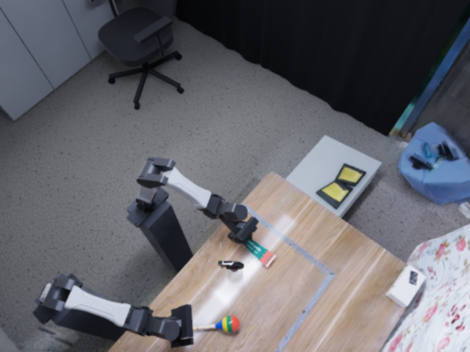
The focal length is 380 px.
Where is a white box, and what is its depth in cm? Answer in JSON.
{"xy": [401, 295], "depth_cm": 139.0}
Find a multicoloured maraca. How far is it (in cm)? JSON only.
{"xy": [225, 322], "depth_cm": 137.5}
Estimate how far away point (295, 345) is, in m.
1.376
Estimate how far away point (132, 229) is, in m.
2.554
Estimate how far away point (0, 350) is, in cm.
205.4
